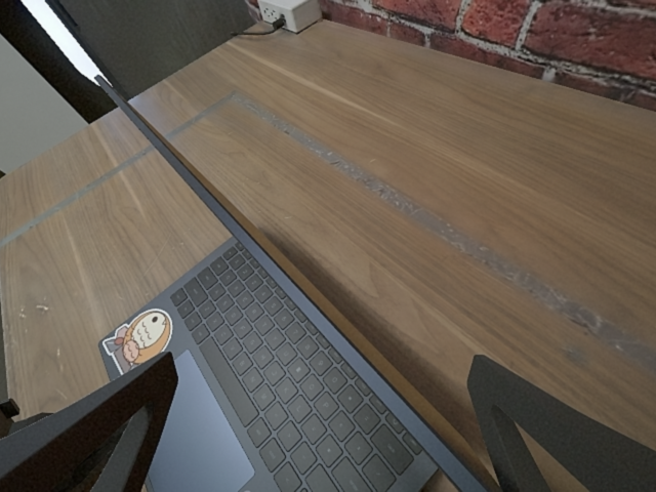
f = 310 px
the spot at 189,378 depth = 28.7 cm
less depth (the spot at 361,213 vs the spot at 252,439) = the spot at 252,439
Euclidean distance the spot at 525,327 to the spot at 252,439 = 24.3 cm
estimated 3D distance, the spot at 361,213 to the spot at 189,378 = 24.7 cm
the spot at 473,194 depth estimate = 34.7 cm
